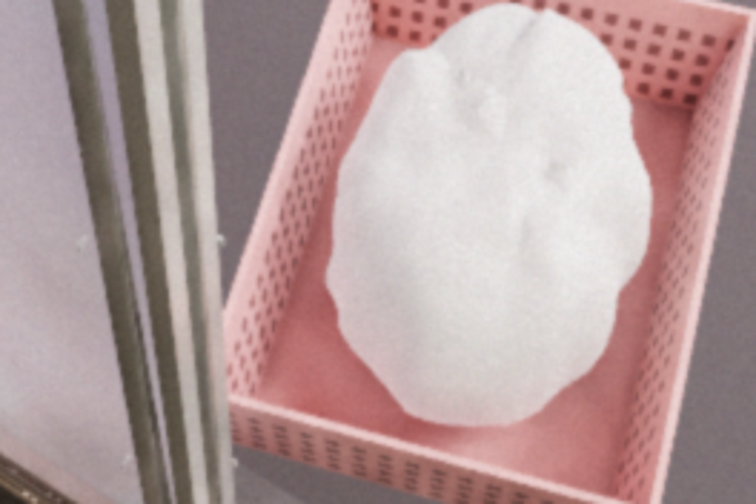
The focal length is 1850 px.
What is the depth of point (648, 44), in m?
0.93
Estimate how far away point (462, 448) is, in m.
0.86
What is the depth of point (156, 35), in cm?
49.7
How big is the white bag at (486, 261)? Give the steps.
Real size ≈ 20.2 cm
Edge pixels: (468, 426), (515, 3)
Size in the image = √((515 − 468)² + (426 − 3)²) = 426 px
